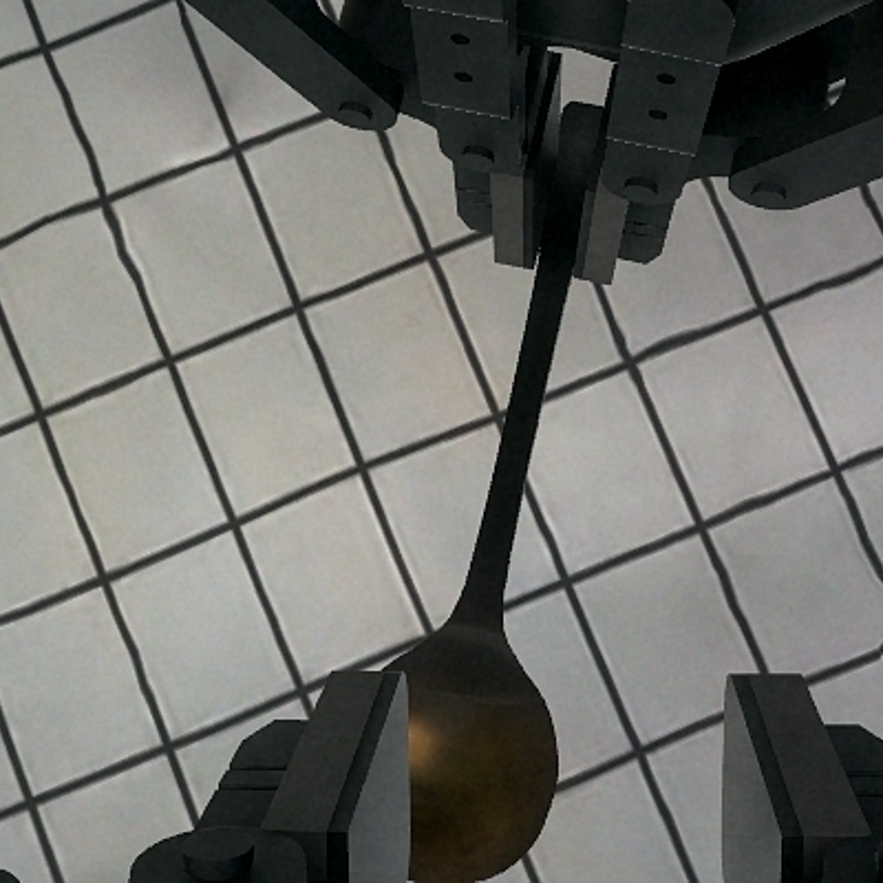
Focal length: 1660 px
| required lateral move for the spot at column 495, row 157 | Left |
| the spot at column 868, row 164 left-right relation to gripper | Right |
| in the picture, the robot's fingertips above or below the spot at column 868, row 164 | Below |
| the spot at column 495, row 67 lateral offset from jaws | Left: 0.4 in |
